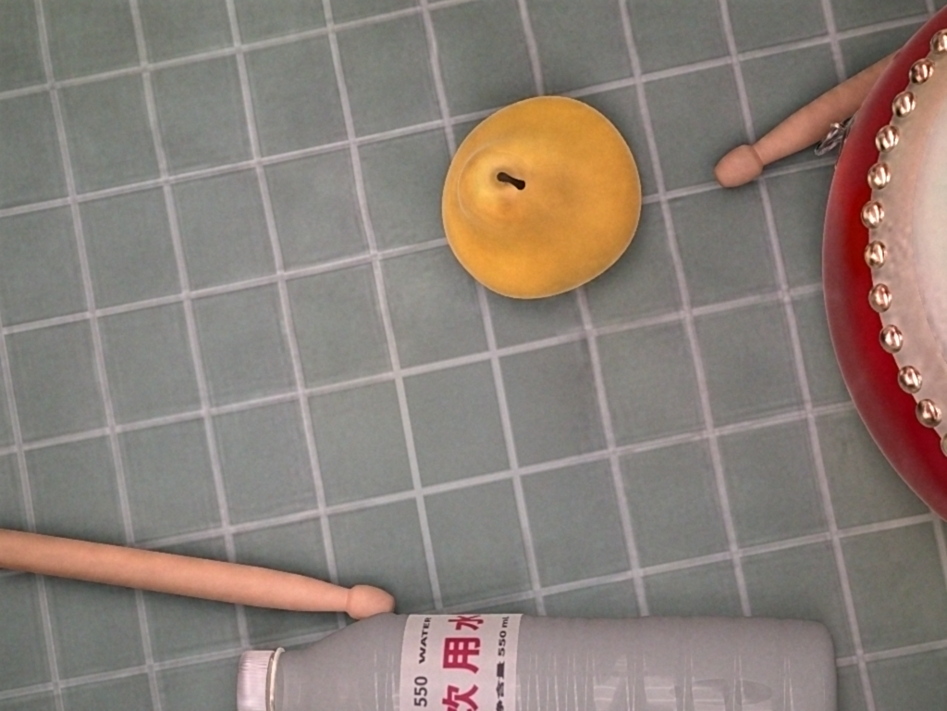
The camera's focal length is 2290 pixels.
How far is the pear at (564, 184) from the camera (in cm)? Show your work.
Actual size ≈ 7.8 cm
Edge pixels: (448, 243), (630, 152)
Apparent size = sqrt((630 - 448)^2 + (243 - 152)^2) = 203 px
Depth = focal length * actual size / apparent size = 2290 * 7.8 / 203 = 88.0 cm
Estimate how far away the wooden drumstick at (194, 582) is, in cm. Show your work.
Actual size ≈ 1.5 cm
Edge pixels: (193, 597), (198, 558)
Apparent size = sqrt((198 - 193)^2 + (597 - 558)^2) = 39 px
Depth = focal length * actual size / apparent size = 2290 * 1.5 / 39 = 88.1 cm
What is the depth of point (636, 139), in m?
0.921
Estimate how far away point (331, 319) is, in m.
0.927
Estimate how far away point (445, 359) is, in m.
0.921
